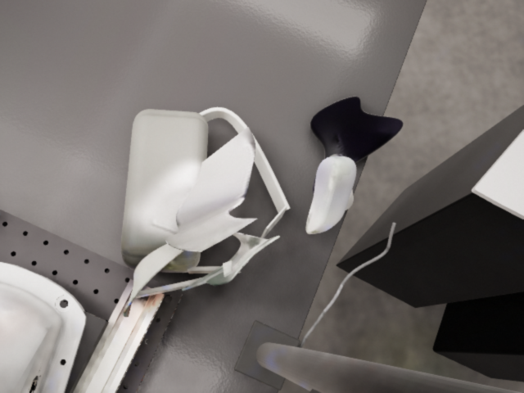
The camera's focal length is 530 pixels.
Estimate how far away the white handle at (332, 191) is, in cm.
56.4
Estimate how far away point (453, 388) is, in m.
0.172
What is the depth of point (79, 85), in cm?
65.8
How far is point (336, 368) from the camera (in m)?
0.292
